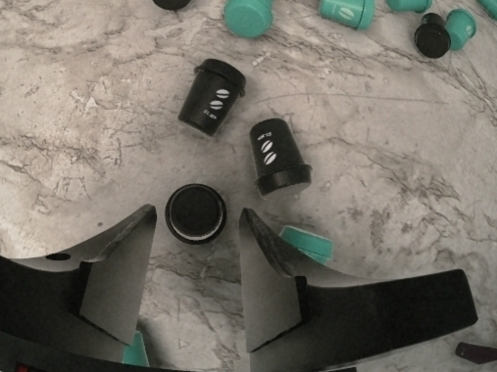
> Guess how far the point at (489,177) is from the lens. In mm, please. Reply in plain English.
Depth: 198 millimeters.
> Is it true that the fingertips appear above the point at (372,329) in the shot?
Yes.
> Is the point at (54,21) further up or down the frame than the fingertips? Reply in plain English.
In the frame, the point at (54,21) appears further up.
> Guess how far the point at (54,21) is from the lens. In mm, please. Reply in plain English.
Depth: 218 millimeters.
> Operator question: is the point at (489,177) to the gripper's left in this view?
No
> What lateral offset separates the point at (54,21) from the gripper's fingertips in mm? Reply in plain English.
132 millimeters to the left to line up with the point at (54,21).
